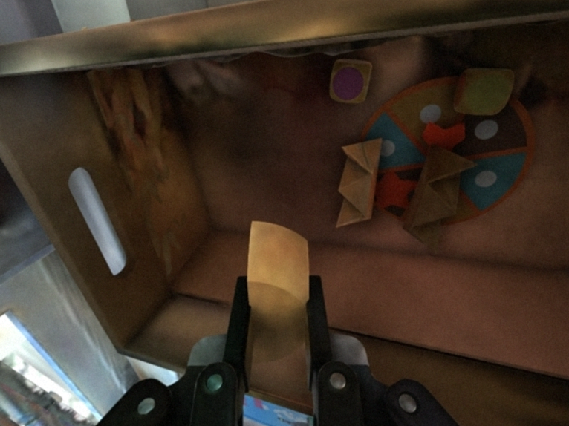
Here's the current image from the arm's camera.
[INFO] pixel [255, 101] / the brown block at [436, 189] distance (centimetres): 12.9
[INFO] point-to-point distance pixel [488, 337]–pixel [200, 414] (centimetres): 17.1
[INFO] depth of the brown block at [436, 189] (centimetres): 16.2
